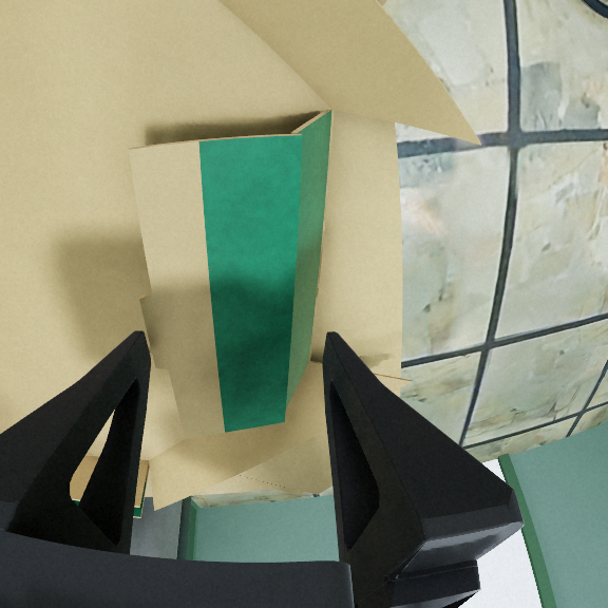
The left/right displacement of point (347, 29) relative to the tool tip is 3.3 cm to the right.
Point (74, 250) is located 8.5 cm from the end effector's fingertips.
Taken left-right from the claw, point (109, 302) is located 6.0 cm to the left.
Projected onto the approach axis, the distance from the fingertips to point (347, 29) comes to 3.9 cm.
